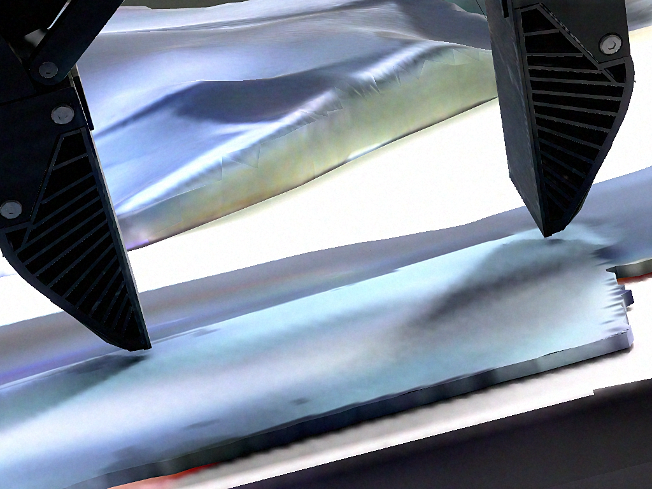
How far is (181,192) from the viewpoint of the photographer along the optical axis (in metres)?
0.699

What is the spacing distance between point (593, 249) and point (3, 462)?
0.136m

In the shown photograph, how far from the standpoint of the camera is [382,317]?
17.99 inches

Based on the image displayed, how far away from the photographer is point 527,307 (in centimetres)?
42.8

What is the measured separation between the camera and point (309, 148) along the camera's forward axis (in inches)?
29.35

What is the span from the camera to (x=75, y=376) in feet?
1.582

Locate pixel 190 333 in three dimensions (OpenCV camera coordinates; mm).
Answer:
(-30, 20, 497)

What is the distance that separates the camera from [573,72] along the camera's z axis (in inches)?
18.53

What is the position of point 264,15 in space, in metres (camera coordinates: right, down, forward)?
(-0.027, -0.099, 0.957)

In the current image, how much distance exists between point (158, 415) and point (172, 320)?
10.3cm

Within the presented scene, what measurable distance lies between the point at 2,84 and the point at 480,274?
111 millimetres

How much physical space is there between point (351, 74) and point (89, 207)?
0.340 meters

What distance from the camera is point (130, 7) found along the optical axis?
101.7 centimetres

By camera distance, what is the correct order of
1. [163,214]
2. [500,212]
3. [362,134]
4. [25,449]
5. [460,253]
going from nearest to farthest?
1. [25,449]
2. [460,253]
3. [500,212]
4. [163,214]
5. [362,134]

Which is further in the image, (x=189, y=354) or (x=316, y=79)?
(x=316, y=79)

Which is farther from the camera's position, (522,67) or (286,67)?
(286,67)

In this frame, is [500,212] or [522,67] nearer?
[522,67]

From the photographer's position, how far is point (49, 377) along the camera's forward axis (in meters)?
0.489

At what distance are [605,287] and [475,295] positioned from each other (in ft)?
0.116

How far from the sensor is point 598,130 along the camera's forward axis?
0.481 m

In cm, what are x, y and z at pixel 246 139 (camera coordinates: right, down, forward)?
(-2.6, -3.5, 73.3)

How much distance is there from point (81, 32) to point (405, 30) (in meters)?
0.475

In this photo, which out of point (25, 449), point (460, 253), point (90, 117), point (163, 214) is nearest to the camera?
point (25, 449)
